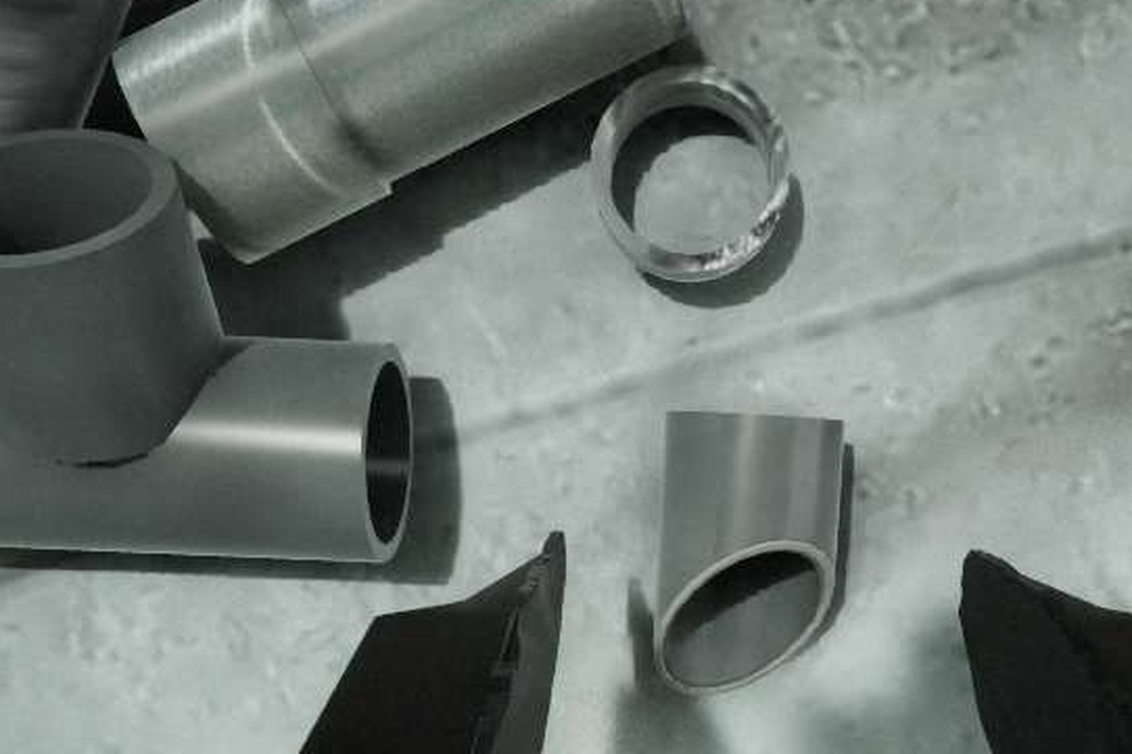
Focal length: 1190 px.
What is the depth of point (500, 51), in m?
0.14
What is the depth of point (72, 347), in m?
0.12
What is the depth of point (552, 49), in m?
0.14
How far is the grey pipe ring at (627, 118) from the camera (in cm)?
14.5
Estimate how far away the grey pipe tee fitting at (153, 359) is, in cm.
13.7
